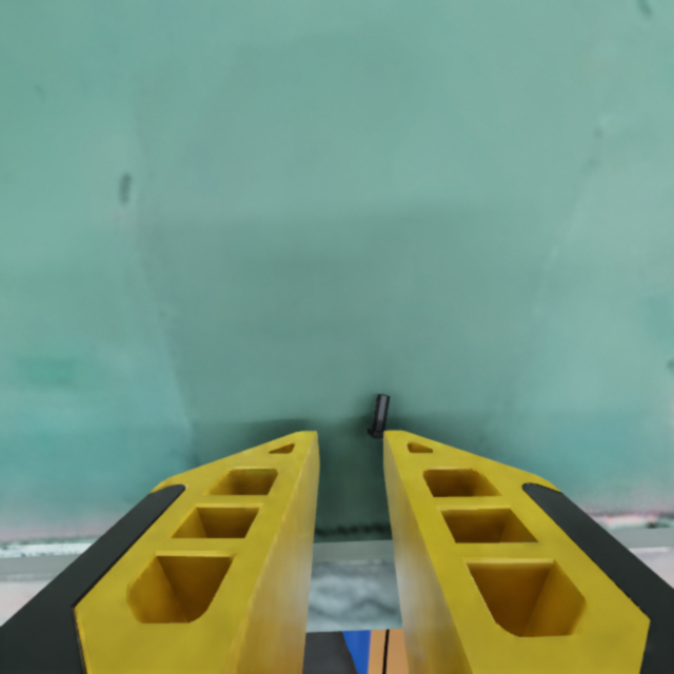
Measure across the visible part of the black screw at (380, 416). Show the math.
Physical size: about 1.2 cm
Endpoints: (373, 438), (387, 395)
Size in pixels = sqrt((387 - 373)^2 + (438 - 395)^2) = 45 px
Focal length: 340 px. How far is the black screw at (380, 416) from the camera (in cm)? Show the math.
Distance = focal length * physical size / size in pixels = 340 * 1.2 / 45 = 9.1 cm
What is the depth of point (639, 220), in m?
0.095
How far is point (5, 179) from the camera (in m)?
0.096
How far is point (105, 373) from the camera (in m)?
0.101
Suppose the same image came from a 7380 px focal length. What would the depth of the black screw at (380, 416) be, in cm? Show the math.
Distance = focal length * physical size / size in pixels = 7380 * 1.2 / 45 = 196.8 cm
